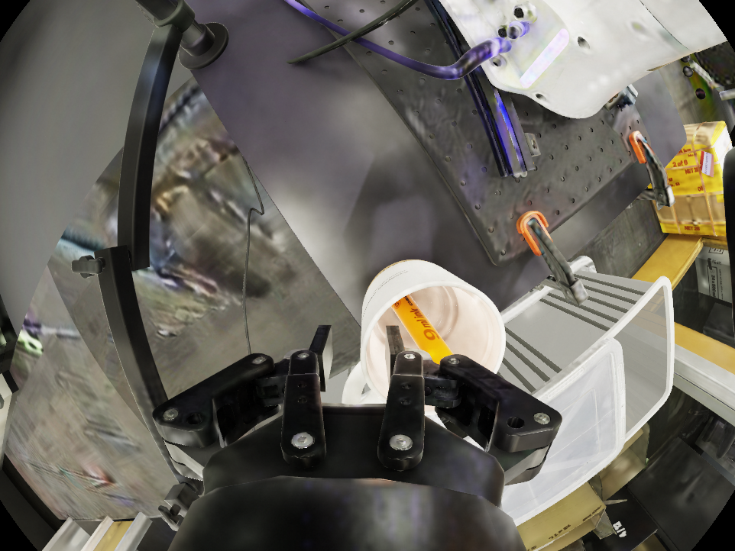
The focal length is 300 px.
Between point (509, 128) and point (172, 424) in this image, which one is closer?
point (172, 424)

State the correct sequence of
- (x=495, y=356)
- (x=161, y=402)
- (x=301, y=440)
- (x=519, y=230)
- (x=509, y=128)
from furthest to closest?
(x=519, y=230) → (x=509, y=128) → (x=161, y=402) → (x=495, y=356) → (x=301, y=440)

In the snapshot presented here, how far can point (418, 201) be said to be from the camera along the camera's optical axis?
25.9 centimetres

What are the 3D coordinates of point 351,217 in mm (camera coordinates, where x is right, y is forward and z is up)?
(-14, 261, 52)

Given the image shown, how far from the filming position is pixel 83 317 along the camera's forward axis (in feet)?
3.464

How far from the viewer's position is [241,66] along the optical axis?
0.229 m

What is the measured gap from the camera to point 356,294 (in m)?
0.274

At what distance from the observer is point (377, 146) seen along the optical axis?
0.818 feet

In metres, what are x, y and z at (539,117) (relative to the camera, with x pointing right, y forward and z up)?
(0.175, 0.235, 0.159)

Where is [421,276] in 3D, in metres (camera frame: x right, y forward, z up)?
(0.032, 0.172, -0.001)

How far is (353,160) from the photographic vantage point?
0.824ft

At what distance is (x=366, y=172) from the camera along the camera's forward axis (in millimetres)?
253

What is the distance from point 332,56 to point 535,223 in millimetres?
248

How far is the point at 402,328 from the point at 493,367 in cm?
10.4

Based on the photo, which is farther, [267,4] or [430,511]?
[267,4]

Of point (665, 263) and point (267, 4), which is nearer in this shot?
point (267, 4)

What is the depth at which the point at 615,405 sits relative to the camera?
0.461 m

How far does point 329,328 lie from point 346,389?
0.090 m

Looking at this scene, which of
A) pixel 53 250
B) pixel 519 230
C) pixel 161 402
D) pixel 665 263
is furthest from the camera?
pixel 53 250

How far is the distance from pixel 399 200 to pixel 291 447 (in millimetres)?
228

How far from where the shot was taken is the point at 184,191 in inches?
37.82

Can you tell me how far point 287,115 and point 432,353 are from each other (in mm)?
238

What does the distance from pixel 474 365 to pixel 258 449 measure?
0.087 m
